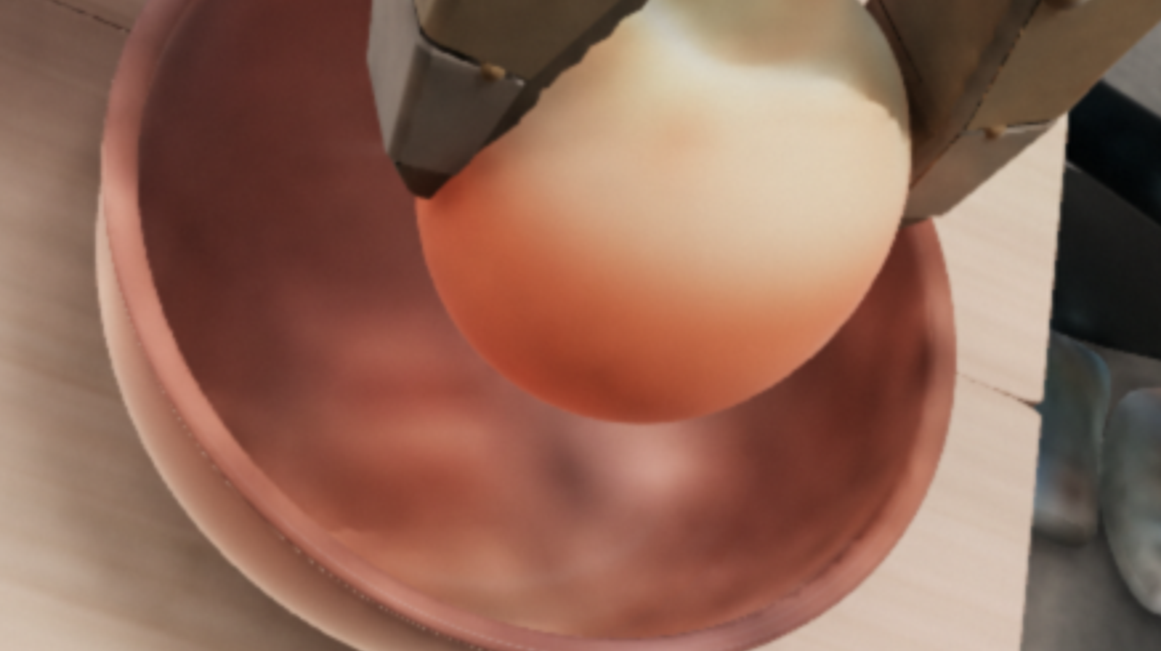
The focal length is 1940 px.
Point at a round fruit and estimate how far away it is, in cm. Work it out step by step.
Position in the image: (715, 232)
Edges: (500, 374), (887, 41)
Apparent size = √((887 − 500)² + (374 − 41)²) = 511 px
True size ≈ 7.1 cm
Depth = focal length × true size ÷ apparent size = 1940 × 7.1 ÷ 511 = 27.0 cm
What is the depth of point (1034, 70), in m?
0.256
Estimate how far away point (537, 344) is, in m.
0.271
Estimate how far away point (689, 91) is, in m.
0.250
